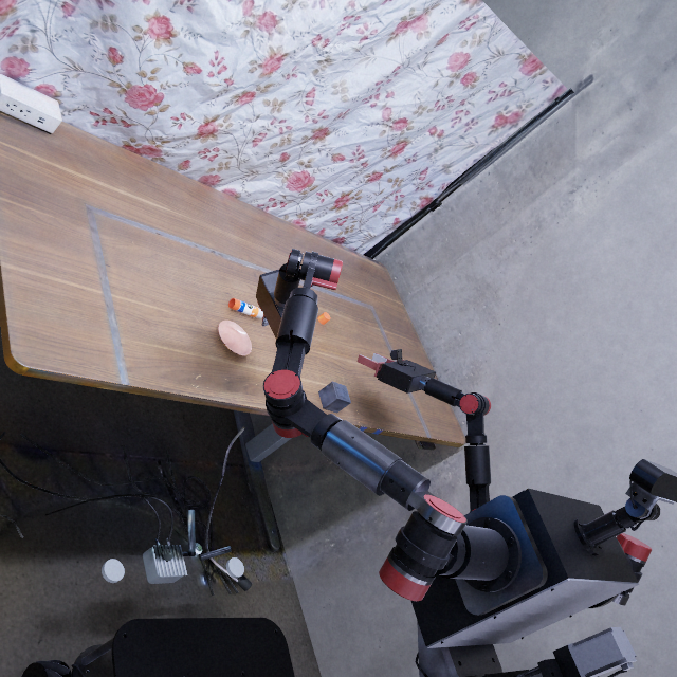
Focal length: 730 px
Which is nearer to us in this shot, the white power strip at x=49, y=112 or the surface at x=545, y=81?
[A] the white power strip at x=49, y=112
[B] the surface at x=545, y=81
A
If I'm looking through this camera, how far away is the pink disc at x=232, y=334?
[A] 1.73 m
[B] 0.89 m
[C] 3.36 m
[D] 0.46 m
A
Need to know the nearer one: the dark gray block at x=331, y=392 or the surface at x=209, y=492.
[A] the surface at x=209, y=492
[B] the dark gray block at x=331, y=392
B
I'm trying to figure out how much farther back the surface at x=329, y=628 is than the surface at x=351, y=95. Any idea?
[A] 0.36 m
[B] 0.58 m
B
How far is it from the dark gray block at x=331, y=392 over to the pink disc at x=232, y=334?
[A] 0.29 m
[B] 0.42 m
A
Can you tell how far the surface at x=75, y=409 is from the camera?
[A] 2.41 m
[B] 5.28 m
A
What depth would a depth sensor at the camera report for the surface at x=414, y=559?
[A] 1.80 m
[B] 0.35 m
[C] 1.04 m
[D] 0.60 m
C
